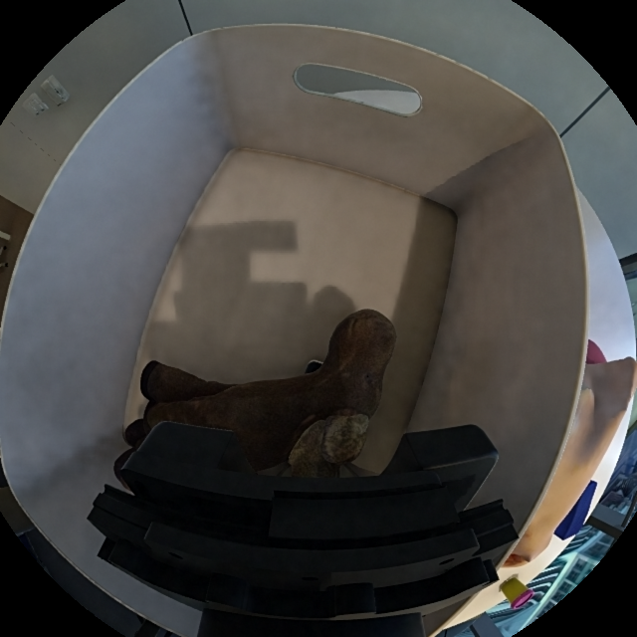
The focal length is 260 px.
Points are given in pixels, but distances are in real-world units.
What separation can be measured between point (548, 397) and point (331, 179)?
25.9 centimetres

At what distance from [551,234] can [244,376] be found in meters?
0.252

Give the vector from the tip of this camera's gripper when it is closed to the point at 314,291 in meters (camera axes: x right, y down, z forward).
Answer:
(-0.002, -0.114, 0.084)

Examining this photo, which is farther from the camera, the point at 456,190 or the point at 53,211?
the point at 456,190

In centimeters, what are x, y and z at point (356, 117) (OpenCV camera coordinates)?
(3.2, -17.0, 16.9)

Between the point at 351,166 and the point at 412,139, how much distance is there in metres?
0.076

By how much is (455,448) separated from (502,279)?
0.502 ft

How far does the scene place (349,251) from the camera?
231 millimetres

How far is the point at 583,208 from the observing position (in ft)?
0.841

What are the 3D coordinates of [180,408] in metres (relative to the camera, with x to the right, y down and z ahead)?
(-0.089, 0.058, 0.142)

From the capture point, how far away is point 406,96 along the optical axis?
0.883 feet

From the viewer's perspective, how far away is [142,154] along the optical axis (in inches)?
5.34

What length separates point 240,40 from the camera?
106 millimetres

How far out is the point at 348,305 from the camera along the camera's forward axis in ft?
0.737

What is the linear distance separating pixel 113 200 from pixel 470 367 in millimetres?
283

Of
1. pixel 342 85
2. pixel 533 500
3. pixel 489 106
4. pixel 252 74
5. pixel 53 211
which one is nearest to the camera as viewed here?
pixel 533 500

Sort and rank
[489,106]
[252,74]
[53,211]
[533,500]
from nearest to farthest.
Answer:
[533,500], [53,211], [489,106], [252,74]

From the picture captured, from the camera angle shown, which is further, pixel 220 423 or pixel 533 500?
pixel 220 423

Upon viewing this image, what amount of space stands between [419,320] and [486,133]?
0.577ft

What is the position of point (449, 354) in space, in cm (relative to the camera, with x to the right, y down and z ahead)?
(10.6, 2.9, 18.8)

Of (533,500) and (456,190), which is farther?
(456,190)

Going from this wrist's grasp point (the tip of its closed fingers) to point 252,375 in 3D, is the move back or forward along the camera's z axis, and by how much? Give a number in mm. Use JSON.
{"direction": "forward", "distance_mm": 75}

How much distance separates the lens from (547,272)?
10.0 cm

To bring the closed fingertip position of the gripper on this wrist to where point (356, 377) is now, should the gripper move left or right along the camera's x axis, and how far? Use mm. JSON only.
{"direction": "right", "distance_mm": 24}

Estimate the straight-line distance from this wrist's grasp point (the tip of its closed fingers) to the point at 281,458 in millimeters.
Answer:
22

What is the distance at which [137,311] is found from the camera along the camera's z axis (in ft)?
0.657

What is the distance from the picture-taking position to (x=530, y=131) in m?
0.104
